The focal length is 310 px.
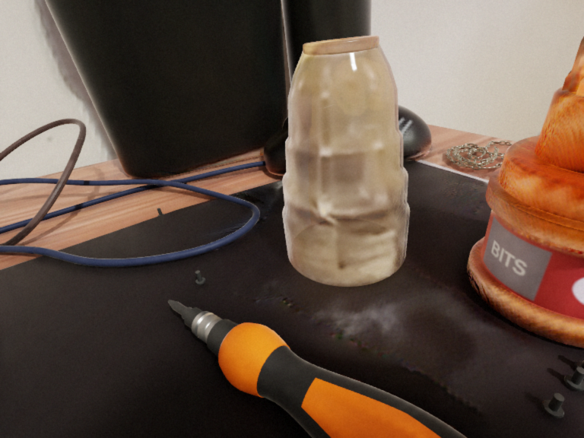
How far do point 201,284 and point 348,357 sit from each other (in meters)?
0.067

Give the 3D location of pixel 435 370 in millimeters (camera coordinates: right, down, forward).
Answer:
(41, 43, 89)

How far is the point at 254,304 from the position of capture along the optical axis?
0.118 m

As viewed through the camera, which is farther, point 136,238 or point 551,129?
point 136,238

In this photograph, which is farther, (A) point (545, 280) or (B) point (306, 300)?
(B) point (306, 300)

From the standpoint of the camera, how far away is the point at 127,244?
16.5 centimetres

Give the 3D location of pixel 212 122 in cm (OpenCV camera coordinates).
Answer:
(-6.2, -7.5, 24.3)

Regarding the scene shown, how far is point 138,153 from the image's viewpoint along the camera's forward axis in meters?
0.238

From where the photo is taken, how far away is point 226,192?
217 millimetres

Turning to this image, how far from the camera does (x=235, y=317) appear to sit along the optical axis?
0.373ft

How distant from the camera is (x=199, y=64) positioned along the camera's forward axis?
8.71 inches

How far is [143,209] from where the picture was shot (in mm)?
207

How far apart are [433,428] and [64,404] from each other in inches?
3.93

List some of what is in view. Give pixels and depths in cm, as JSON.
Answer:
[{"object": "translucent ribbed container", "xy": [338, 122], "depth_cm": 9.6}, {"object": "blue cable", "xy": [256, 215], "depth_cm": 17.2}, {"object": "screw", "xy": [571, 382], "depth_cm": 8.1}, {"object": "dark cable", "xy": [11, 148], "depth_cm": 23.4}]

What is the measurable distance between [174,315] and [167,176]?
0.163m

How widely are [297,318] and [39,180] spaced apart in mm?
223

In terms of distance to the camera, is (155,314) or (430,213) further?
(430,213)

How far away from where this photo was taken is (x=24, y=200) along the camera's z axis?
24.3 centimetres
